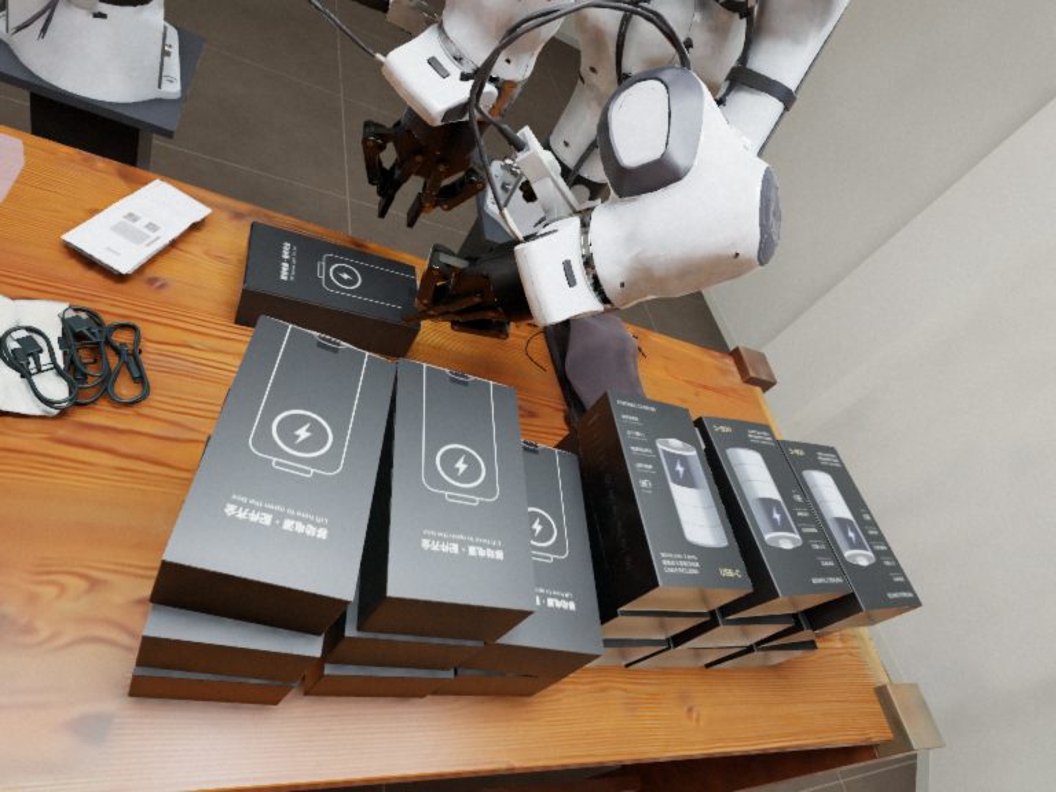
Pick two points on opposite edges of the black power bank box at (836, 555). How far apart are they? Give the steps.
Physical size: about 21.6 cm
Edges: (778, 440), (871, 625)
Apparent size = sqrt((871 - 778)^2 + (625 - 440)^2) = 207 px
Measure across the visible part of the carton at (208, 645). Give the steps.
Physical size: about 9.7 cm
Edges: (141, 634), (313, 663)
Apparent size = sqrt((313 - 141)^2 + (663 - 634)^2) = 174 px
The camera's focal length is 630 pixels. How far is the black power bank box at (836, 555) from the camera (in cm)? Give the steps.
Distance from the camera = focal length * physical size / apparent size = 630 * 21.6 / 207 = 65.7 cm
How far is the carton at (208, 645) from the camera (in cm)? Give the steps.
Distance from the camera = focal length * physical size / apparent size = 630 * 9.7 / 174 = 35.1 cm
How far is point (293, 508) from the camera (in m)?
0.36
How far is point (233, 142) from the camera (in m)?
1.90
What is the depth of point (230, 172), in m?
1.81
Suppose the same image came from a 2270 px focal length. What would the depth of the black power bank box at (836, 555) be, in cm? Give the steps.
Distance from the camera = focal length * physical size / apparent size = 2270 * 21.6 / 207 = 236.9 cm
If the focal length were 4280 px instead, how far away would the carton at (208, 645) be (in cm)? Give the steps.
Distance from the camera = focal length * physical size / apparent size = 4280 * 9.7 / 174 = 238.6 cm
